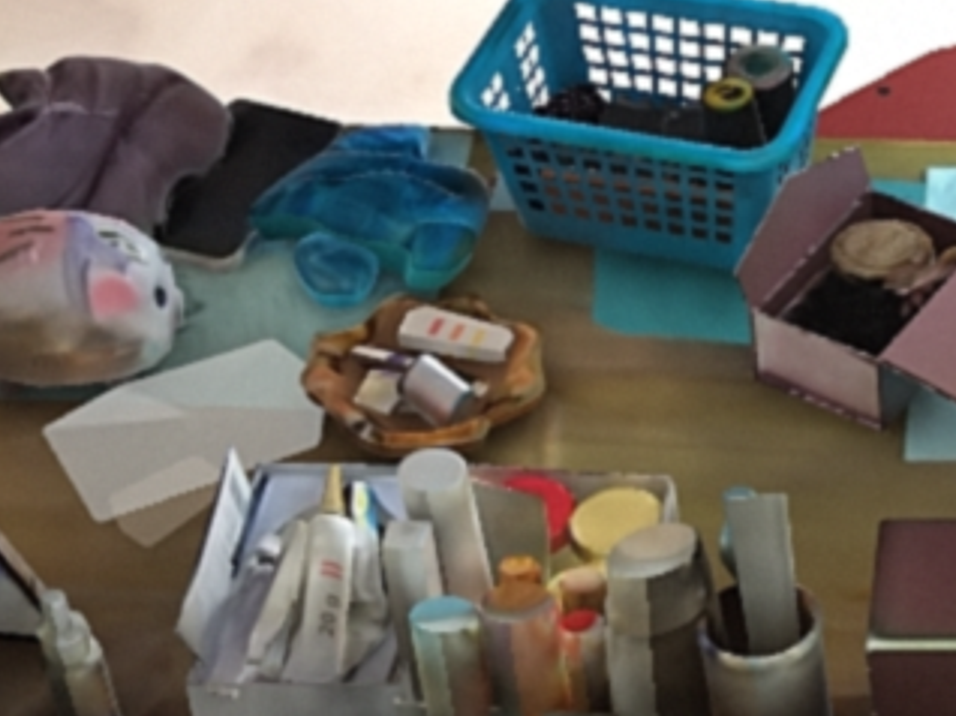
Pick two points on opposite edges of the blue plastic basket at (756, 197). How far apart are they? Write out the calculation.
Real size ≈ 24.5 cm
Edge pixels: (451, 81), (810, 144)
Size in the image = √((810 - 451)² + (144 - 81)²) = 364 px
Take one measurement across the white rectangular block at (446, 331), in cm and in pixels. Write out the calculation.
Real size ≈ 7.6 cm
Edge pixels: (401, 324), (510, 343)
Size in the image = √((510 - 401)² + (343 - 324)²) = 111 px
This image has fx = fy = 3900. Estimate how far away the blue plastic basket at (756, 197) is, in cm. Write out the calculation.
Distance = focal length × real size / size in the image = 3900 × 24.5 / 364 = 262.5 cm
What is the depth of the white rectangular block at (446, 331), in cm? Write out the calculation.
Distance = focal length × real size / size in the image = 3900 × 7.6 / 111 = 267.0 cm
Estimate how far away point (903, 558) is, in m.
2.198
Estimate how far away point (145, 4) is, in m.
4.144
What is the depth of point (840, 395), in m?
2.501
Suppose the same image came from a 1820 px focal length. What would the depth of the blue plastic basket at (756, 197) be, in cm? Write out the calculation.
Distance = focal length × real size / size in the image = 1820 × 24.5 / 364 = 122.5 cm
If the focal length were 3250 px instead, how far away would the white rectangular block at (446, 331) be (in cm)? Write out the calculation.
Distance = focal length × real size / size in the image = 3250 × 7.6 / 111 = 222.5 cm
